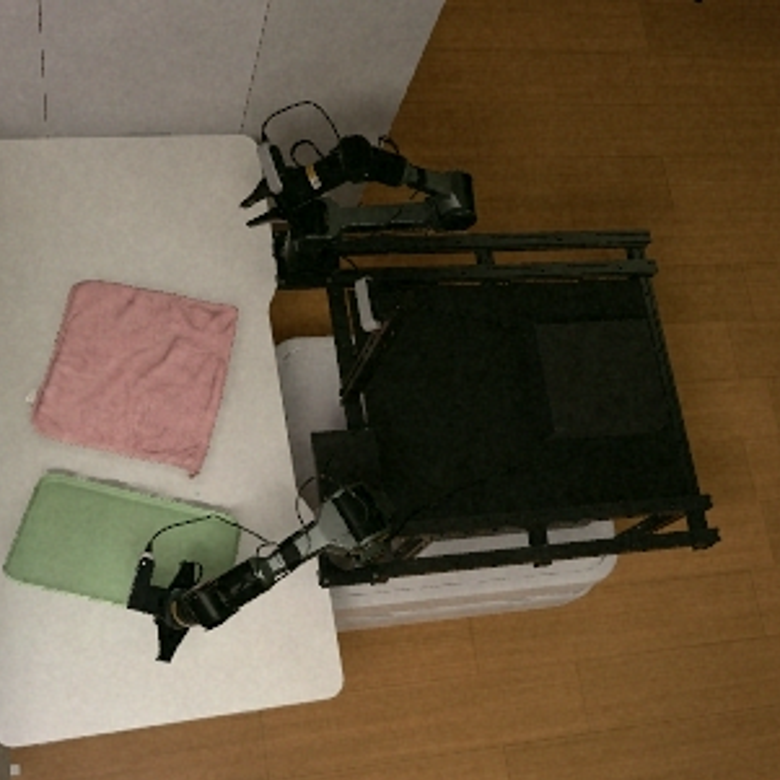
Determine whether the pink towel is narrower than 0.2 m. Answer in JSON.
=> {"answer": false}
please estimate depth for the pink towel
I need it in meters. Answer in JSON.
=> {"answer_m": 2.24}
